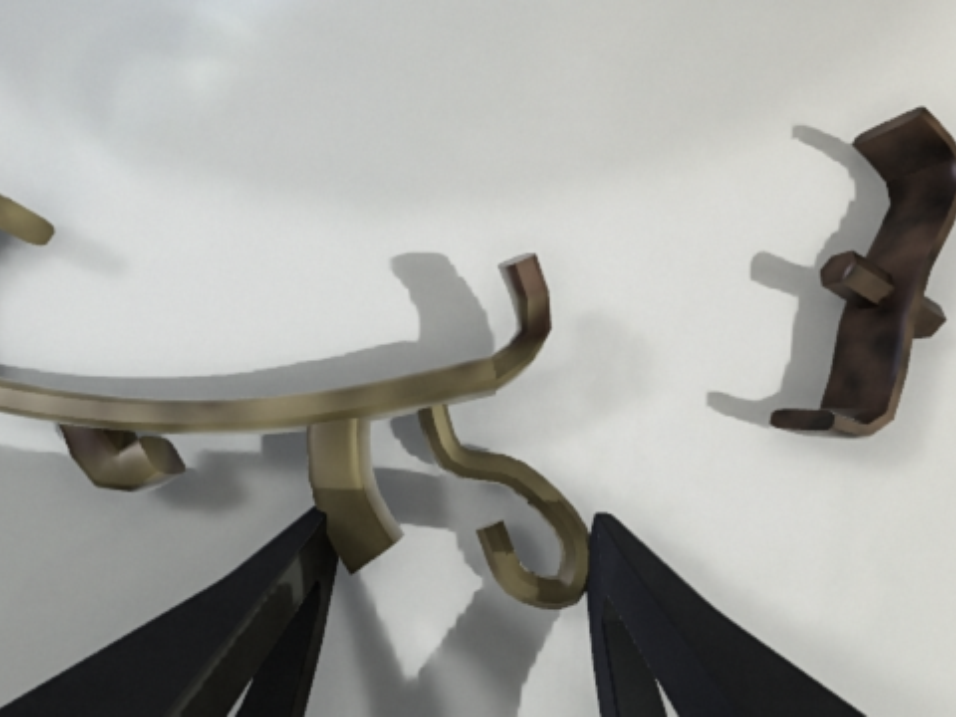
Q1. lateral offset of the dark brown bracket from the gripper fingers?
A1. 79 mm to the right

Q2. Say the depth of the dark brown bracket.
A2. 106 mm

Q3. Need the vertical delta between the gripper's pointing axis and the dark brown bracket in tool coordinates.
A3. 40 mm up

